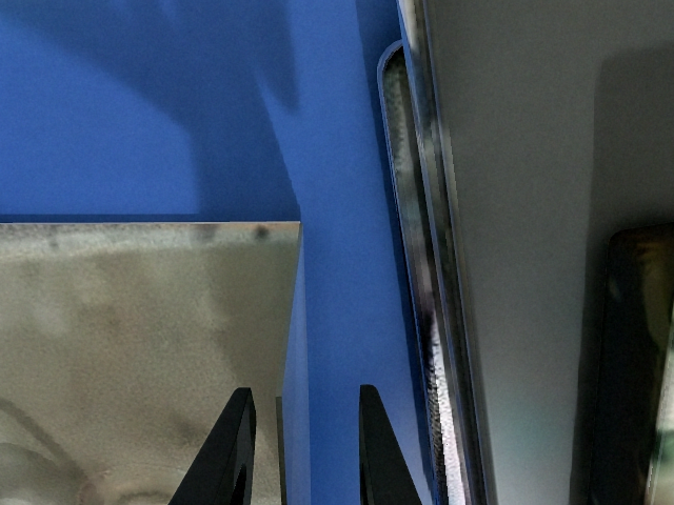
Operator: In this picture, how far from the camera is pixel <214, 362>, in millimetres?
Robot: 165 millimetres.
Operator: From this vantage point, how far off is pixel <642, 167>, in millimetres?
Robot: 88 millimetres.
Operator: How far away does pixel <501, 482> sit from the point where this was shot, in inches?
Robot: 4.8 inches.
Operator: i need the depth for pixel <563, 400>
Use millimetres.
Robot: 111 millimetres.
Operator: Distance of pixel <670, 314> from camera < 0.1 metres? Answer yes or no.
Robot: Yes.
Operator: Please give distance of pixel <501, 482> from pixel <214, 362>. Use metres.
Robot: 0.095 metres.
